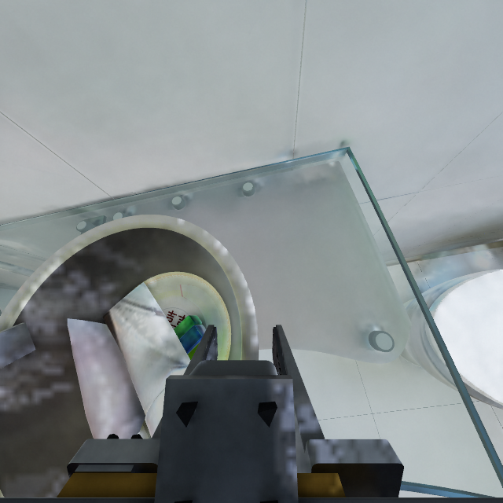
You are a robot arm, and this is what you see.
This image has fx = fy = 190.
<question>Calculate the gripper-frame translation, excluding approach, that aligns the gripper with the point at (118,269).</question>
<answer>left by 14.9 centimetres and up by 2.9 centimetres</answer>
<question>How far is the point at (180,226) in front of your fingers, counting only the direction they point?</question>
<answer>5.0 centimetres</answer>
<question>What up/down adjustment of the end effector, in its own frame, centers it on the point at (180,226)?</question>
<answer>up by 8.0 centimetres</answer>
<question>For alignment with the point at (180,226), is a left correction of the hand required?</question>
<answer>yep</answer>
